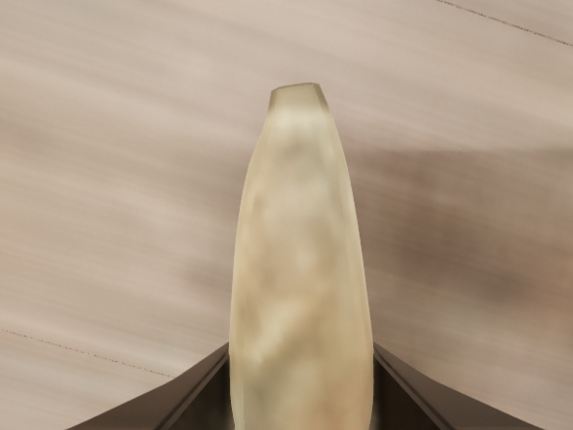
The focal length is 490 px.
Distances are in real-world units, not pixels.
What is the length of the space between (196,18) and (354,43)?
0.050 m

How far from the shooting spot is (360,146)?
0.162 meters

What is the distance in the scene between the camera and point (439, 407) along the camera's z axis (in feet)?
0.228

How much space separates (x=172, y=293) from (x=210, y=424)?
92 mm

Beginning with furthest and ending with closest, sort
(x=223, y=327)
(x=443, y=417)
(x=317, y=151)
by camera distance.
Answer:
(x=223, y=327) → (x=317, y=151) → (x=443, y=417)

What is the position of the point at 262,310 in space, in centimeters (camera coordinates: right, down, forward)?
(-0.5, 1.8, 9.3)

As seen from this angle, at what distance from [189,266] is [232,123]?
0.172 feet

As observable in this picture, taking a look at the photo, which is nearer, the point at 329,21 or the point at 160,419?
the point at 160,419

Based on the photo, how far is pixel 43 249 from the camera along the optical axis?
174 mm

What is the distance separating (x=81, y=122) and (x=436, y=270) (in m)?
0.130

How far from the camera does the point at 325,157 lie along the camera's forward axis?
94mm

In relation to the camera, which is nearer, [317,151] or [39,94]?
[317,151]

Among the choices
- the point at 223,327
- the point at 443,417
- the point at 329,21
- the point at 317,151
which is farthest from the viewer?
the point at 223,327

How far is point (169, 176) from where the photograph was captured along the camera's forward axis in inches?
6.54

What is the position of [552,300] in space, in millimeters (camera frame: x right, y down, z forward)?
(95, 31, 172)

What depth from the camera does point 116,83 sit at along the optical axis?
0.160 metres

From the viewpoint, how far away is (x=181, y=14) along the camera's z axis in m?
0.154

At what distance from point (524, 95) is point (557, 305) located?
0.076 m

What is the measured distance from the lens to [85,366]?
0.184m

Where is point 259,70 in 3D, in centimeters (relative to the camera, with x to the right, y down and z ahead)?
(-0.9, -4.6, 15.7)

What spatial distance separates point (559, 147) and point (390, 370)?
11.0 centimetres

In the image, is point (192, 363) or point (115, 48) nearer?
point (115, 48)

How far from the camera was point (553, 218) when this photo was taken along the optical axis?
0.165 meters
